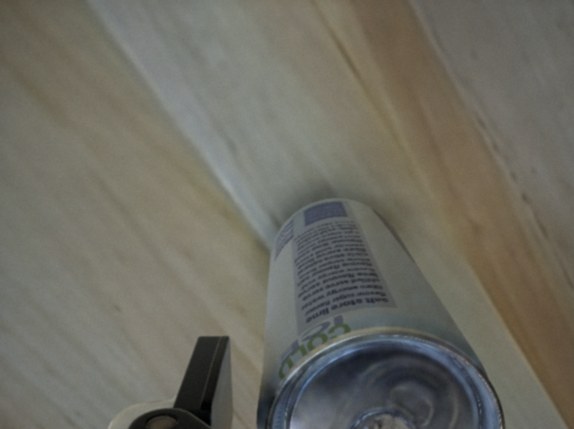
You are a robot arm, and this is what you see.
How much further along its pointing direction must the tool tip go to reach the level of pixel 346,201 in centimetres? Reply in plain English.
Along the gripper's pointing direction, pixel 346,201 lies ahead of the fingertips by 8.8 cm.
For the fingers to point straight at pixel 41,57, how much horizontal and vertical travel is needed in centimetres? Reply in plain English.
For a straight-on approach to pixel 41,57, shift the end effector 11.5 cm to the left and 7.2 cm up.
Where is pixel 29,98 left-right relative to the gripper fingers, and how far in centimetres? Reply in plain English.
The left-right offset of pixel 29,98 with respect to the end effector is 11.9 cm to the left.
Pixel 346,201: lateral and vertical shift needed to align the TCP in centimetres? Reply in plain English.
The alignment correction needed for pixel 346,201 in the gripper's frame is 1.1 cm to the left and 2.0 cm up.
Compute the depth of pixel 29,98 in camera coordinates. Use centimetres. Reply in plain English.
Along the camera's viewing axis, pixel 29,98 is 22.6 cm out.
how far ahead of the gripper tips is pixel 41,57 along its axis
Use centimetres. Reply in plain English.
In the gripper's forward direction, the gap from the tips to pixel 41,57 measures 7.5 cm.
